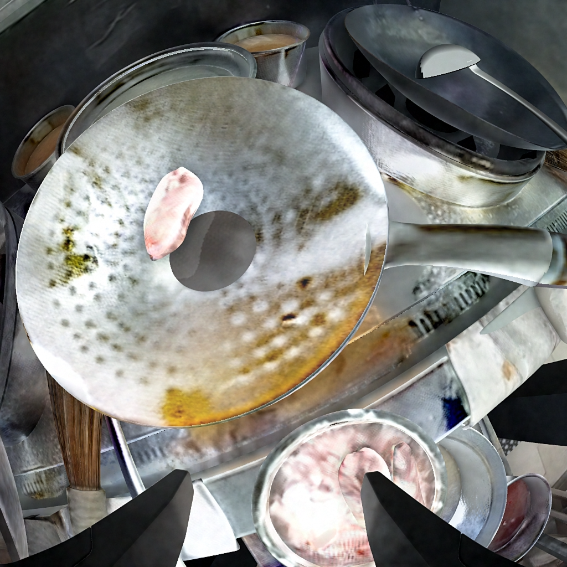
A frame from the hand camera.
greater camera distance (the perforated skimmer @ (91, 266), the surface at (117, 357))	the perforated skimmer @ (91, 266)
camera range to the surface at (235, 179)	208 mm
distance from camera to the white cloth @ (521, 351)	252 mm
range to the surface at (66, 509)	220 mm
